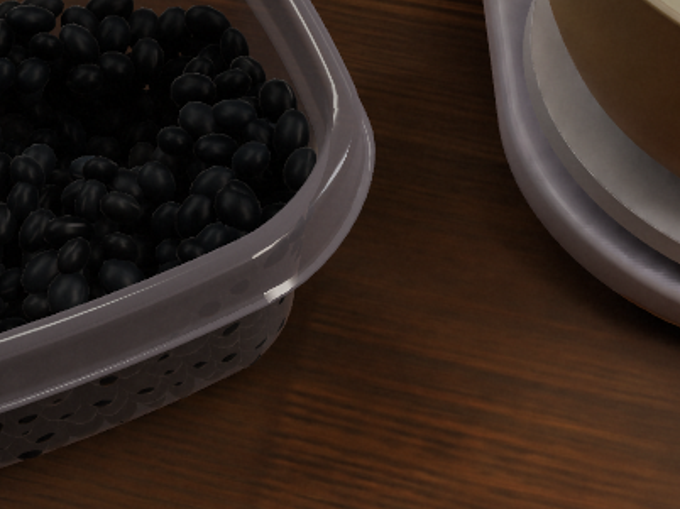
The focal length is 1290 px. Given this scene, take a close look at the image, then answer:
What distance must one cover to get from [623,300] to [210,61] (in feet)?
0.395

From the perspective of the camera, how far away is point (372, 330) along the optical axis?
1.057ft

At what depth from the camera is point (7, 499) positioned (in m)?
0.296

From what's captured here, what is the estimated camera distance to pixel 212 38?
0.308 metres

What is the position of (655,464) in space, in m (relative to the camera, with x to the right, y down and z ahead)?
(0.074, 0.049, 0.303)

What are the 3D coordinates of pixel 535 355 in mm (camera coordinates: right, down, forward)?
(48, 25, 319)

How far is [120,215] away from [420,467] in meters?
0.091

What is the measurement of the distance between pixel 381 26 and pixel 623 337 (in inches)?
4.75

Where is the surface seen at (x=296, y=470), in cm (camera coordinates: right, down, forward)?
(-1.0, 5.0, 30.1)

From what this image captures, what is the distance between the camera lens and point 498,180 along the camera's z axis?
0.349 m

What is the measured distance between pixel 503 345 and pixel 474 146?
0.207ft

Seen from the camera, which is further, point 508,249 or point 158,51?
point 508,249

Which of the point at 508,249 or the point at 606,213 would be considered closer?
the point at 606,213

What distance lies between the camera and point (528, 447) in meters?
0.305

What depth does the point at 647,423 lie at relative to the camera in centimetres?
30.9

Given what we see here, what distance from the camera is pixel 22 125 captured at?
31.2 centimetres

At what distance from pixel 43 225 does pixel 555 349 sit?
128 millimetres

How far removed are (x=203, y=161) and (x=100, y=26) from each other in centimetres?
5.2

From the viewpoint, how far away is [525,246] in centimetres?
33.7

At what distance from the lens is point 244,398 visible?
1.022ft
